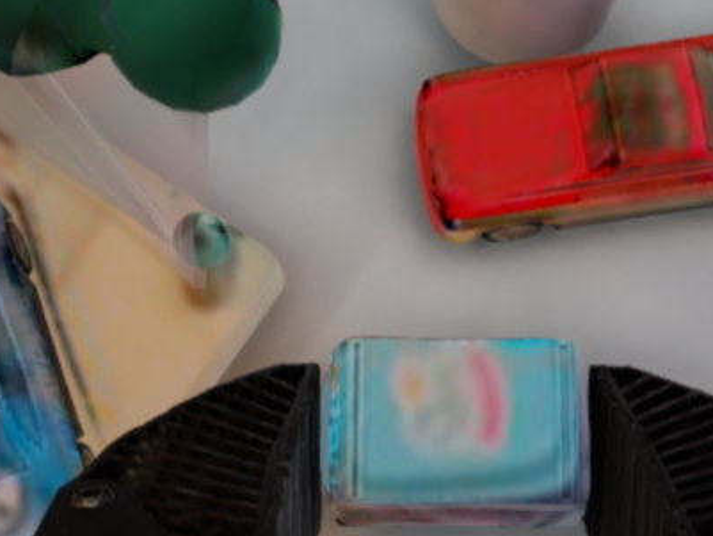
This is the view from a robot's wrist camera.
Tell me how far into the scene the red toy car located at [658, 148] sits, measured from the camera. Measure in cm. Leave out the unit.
19.0

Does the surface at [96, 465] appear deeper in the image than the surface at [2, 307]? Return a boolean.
False

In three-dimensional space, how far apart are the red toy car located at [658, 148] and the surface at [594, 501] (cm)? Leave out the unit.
5.8

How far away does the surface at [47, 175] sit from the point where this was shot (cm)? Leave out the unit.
20.1

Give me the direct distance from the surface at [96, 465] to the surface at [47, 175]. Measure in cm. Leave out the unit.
7.0

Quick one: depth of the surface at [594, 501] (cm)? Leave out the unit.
17.4

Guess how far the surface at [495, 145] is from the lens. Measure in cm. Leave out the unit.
19.5

